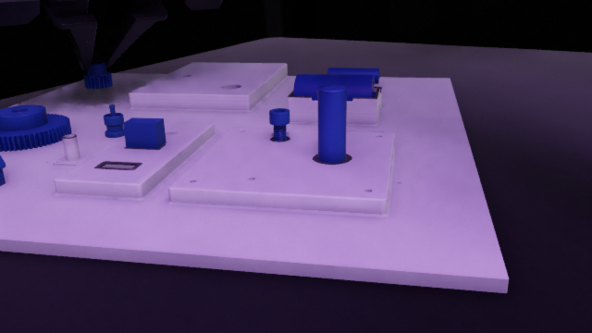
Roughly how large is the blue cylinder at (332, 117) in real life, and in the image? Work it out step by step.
Real size ≈ 4.2 cm
Opposite edges: (332, 85), (332, 162)
Size in pixels = 162 - 85 = 77 px
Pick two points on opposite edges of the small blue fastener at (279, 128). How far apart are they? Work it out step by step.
Real size ≈ 2.0 cm
Opposite edges: (279, 108), (279, 140)
Size in pixels = 140 - 108 = 32 px
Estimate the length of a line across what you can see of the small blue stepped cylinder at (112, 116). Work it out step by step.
Real size ≈ 2.3 cm
Opposite edges: (112, 104), (114, 137)
Size in pixels = √((114 - 112)² + (137 - 104)²) = 33 px
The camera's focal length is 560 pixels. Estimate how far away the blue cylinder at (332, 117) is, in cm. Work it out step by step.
Distance = focal length × real size / size in pixels = 560 × 4.2 / 77 = 30.5 cm
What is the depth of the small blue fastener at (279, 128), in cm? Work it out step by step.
Distance = focal length × real size / size in pixels = 560 × 2.0 / 32 = 35.0 cm
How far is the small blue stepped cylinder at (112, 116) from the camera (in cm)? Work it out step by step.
Distance = focal length × real size / size in pixels = 560 × 2.3 / 33 = 39.0 cm
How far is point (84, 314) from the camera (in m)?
0.207
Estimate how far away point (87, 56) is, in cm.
44.8
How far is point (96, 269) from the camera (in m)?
0.238
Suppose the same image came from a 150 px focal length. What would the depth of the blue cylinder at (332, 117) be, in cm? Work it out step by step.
Distance = focal length × real size / size in pixels = 150 × 4.2 / 77 = 8.2 cm
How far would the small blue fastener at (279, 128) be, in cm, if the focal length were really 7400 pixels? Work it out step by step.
Distance = focal length × real size / size in pixels = 7400 × 2.0 / 32 = 462.5 cm
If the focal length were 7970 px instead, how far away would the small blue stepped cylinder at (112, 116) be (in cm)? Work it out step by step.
Distance = focal length × real size / size in pixels = 7970 × 2.3 / 33 = 555.5 cm
